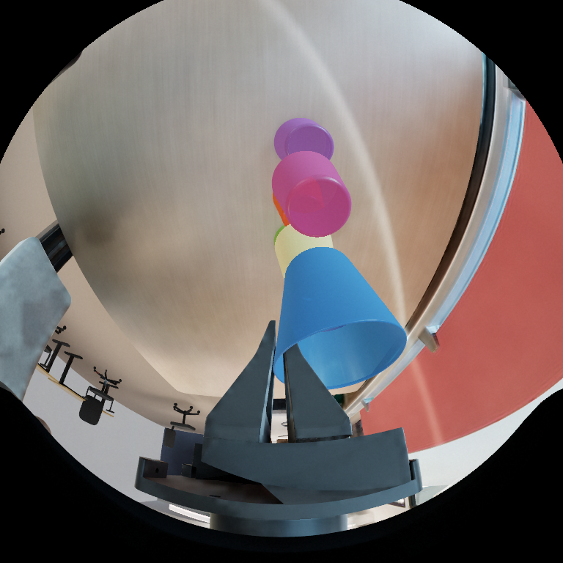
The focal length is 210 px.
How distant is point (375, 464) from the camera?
0.044m

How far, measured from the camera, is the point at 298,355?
0.307ft

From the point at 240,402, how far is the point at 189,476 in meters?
0.065

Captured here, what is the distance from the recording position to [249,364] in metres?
0.087

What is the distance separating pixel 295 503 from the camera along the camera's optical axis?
3.6 centimetres

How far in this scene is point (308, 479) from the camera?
44 mm

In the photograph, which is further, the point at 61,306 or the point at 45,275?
the point at 61,306

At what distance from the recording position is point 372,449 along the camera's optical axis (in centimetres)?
4.9

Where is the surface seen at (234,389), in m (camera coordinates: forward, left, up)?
(0.072, 0.018, -0.042)

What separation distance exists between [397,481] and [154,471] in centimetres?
8.4

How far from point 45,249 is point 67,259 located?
0.239ft

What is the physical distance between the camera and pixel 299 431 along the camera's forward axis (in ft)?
0.181

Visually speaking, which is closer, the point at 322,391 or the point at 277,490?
the point at 277,490

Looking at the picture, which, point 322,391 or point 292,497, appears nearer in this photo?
point 292,497

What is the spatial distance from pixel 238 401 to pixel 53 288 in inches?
17.12

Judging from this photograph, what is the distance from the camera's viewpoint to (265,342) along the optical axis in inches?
4.06

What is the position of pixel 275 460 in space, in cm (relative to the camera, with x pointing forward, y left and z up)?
(4.9, 0.2, -5.6)

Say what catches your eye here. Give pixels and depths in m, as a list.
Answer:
- magenta plastic cup [307, 207]: 0.160 m
- purple plastic cup [305, 138]: 0.190 m
- blue plastic cup [322, 280]: 0.116 m
